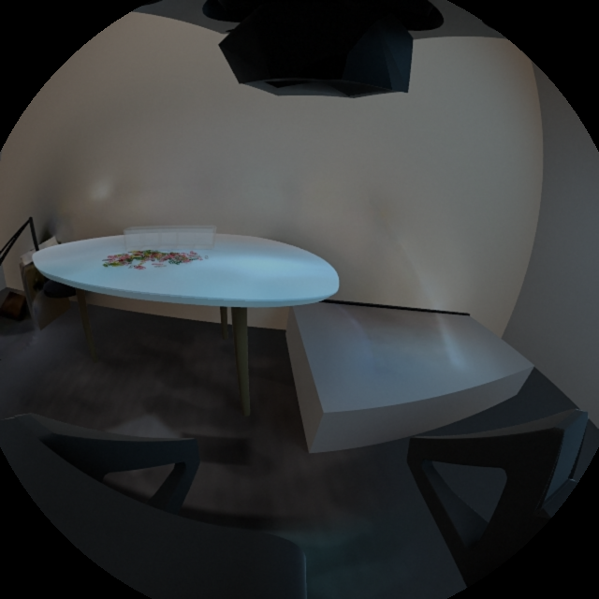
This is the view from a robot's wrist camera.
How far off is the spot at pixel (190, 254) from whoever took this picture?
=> 52.1 cm
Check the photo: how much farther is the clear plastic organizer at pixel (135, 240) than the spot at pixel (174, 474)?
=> 43.7 cm
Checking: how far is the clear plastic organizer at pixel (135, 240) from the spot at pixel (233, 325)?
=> 37.1 cm
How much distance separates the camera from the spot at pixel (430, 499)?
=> 5.7 cm
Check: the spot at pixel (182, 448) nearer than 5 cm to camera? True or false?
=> False
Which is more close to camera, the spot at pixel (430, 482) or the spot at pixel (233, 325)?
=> The spot at pixel (430, 482)
